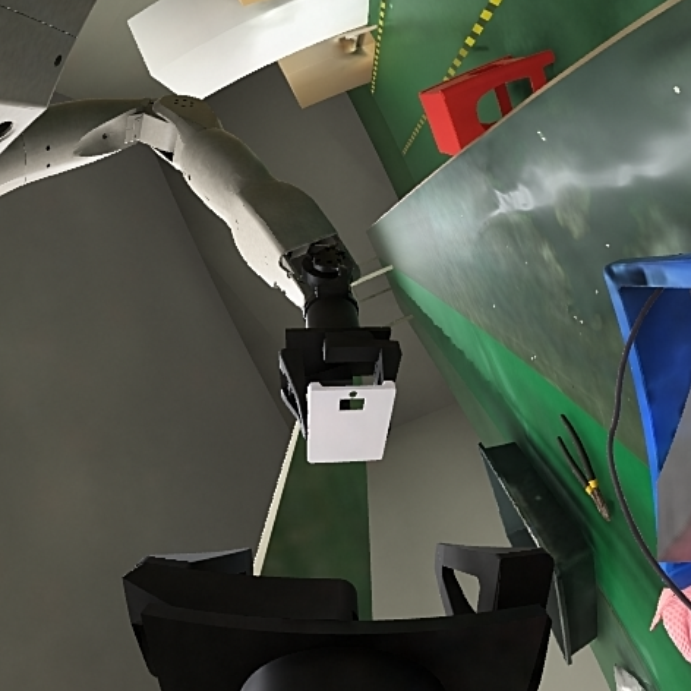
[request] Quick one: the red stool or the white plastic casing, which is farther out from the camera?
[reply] the red stool
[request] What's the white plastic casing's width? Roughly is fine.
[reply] around 7 cm
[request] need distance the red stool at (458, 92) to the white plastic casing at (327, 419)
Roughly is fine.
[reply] around 130 cm
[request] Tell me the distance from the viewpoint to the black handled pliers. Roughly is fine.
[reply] around 49 cm
